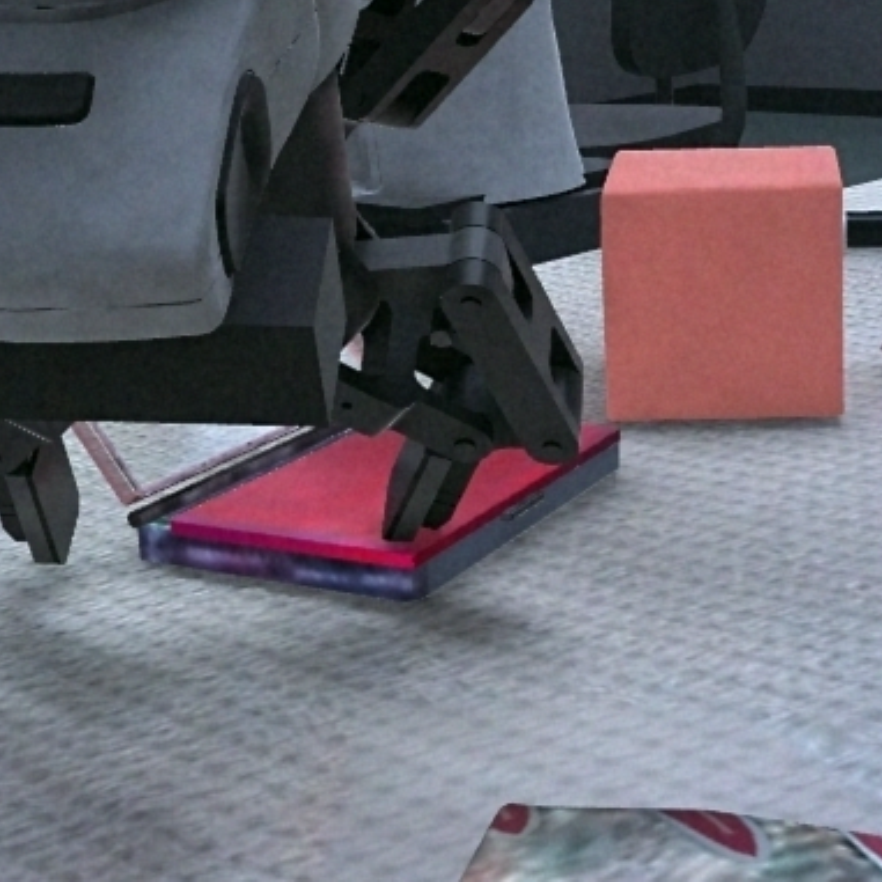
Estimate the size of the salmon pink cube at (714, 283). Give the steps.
Physical size ≈ 7.1 cm
Opposite edges: (602, 286), (842, 281)
Apparent size = √((842 - 602)² + (286 - 281)²) = 240 px
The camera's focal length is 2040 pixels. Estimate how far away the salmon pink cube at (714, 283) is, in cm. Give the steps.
Depth = focal length × physical size / apparent size = 2040 × 7.1 / 240 = 60.4 cm
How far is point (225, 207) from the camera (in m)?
0.315
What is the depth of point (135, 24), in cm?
32.4
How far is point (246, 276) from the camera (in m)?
0.333
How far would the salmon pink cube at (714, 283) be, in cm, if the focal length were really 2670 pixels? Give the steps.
Depth = focal length × physical size / apparent size = 2670 × 7.1 / 240 = 79.0 cm
